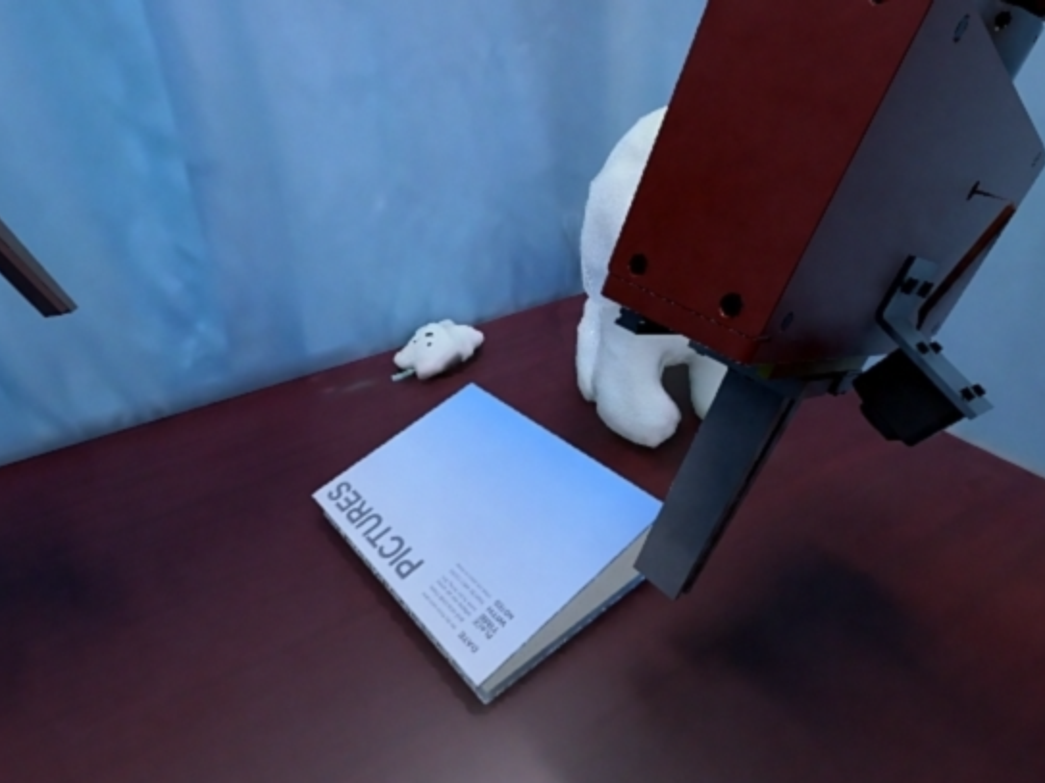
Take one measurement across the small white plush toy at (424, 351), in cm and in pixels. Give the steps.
True size ≈ 7.4 cm
Opposite edges: (396, 363), (478, 330)
Size in pixels = √((478 − 396)² + (363 − 330)²) = 88 px
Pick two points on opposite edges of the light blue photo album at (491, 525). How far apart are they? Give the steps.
True size ≈ 12.3 cm
Opposite edges: (398, 603), (580, 452)
Size in pixels = √((580 − 398)² + (603 − 452)²) = 236 px
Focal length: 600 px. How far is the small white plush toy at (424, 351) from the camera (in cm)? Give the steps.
Distance from the camera = focal length × true size ÷ size in pixels = 600 × 7.4 ÷ 88 = 50.5 cm
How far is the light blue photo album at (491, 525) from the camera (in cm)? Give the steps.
Distance from the camera = focal length × true size ÷ size in pixels = 600 × 12.3 ÷ 236 = 31.3 cm
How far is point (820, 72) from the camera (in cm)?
11.3
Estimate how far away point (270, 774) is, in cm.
24.3
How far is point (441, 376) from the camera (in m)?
0.491
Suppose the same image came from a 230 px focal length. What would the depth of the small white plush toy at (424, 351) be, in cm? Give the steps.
Distance from the camera = focal length × true size ÷ size in pixels = 230 × 7.4 ÷ 88 = 19.3 cm
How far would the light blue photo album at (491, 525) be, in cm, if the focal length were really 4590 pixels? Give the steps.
Distance from the camera = focal length × true size ÷ size in pixels = 4590 × 12.3 ÷ 236 = 239.2 cm
